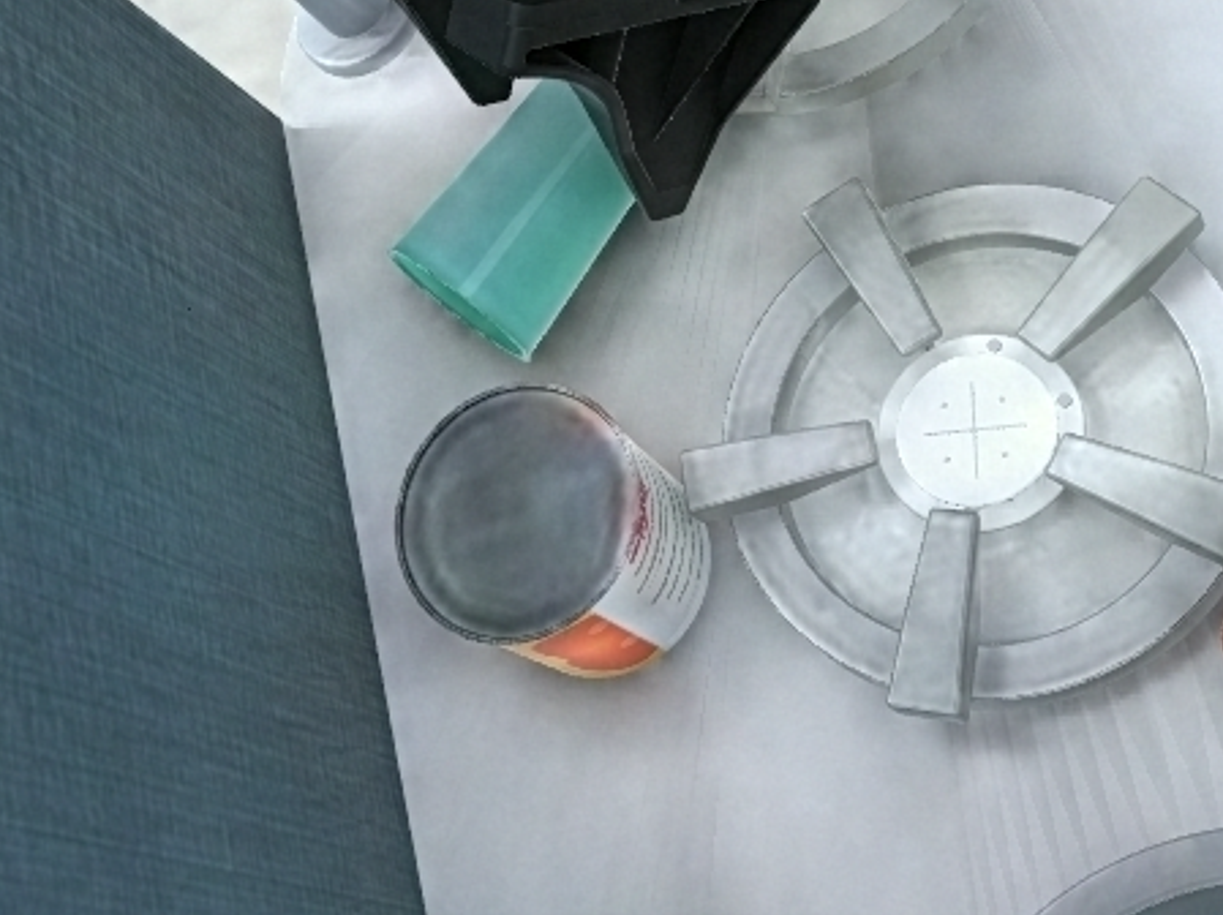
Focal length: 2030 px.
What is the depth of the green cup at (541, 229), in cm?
54.2
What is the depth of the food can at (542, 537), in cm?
50.4
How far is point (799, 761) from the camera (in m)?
0.49
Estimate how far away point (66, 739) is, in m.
0.41
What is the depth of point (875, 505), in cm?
49.4
